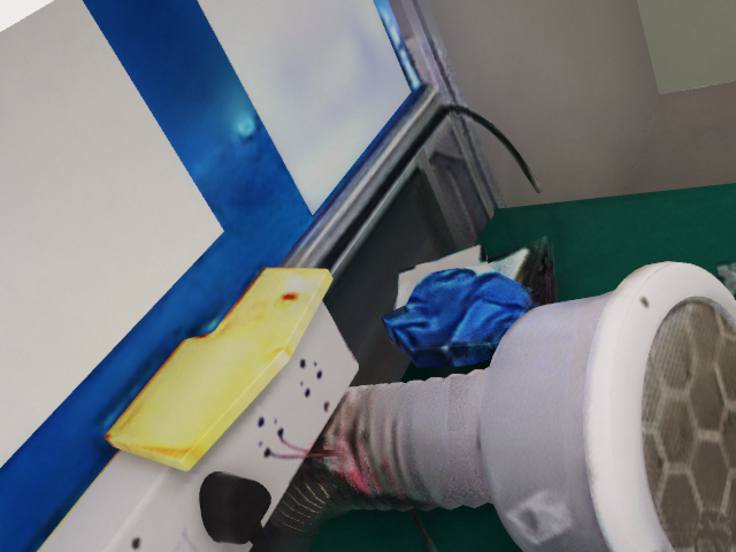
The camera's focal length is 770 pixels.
please estimate depth for the black plug located at (230, 498)
a: 0.223 metres
b: 0.433 metres
b
Point (296, 438) and point (646, 312): which one is nearer to the camera?
a: point (646, 312)
b: point (296, 438)
a
Please compare point (368, 453) and point (415, 319) and say which is nearer to the camera.
a: point (368, 453)
b: point (415, 319)
a
What's the z-distance of point (568, 482) from the camera?
a: 0.392 metres
b: 1.660 metres
c: 0.807 metres
a
depth from camera for point (163, 377)
a: 0.773 metres
b: 0.487 metres
c: 0.307 metres
d: 1.229 metres
b
